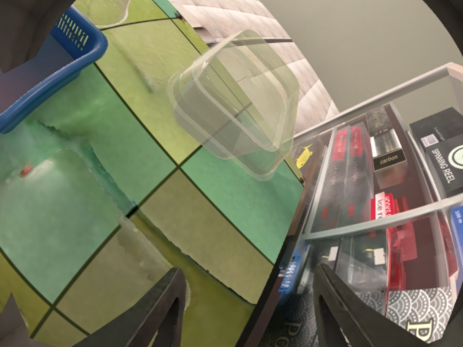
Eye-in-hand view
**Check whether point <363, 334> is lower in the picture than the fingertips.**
yes

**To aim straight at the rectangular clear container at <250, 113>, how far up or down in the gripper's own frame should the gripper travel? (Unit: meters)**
up: 0.054 m

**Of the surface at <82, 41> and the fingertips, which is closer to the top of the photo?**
the surface at <82, 41>

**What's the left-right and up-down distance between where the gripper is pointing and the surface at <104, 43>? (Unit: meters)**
left: 0.146 m, up: 0.138 m

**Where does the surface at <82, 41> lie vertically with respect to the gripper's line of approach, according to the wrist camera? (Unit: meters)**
up: 0.150 m

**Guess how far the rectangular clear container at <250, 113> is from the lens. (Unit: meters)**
~0.175 m

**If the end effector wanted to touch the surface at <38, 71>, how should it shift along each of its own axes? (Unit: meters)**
left: 0.224 m, up: 0.129 m, forward: 0.101 m

